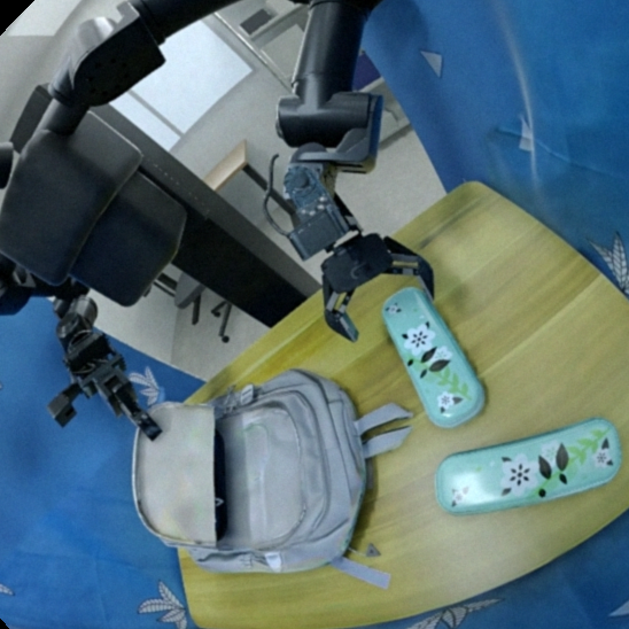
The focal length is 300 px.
the grey backpack @ (303, 502) or point (453, 266) in front:
the grey backpack @ (303, 502)
point (214, 552) or point (370, 602) in front:
point (370, 602)
point (482, 576) or point (65, 402) in front:
point (482, 576)
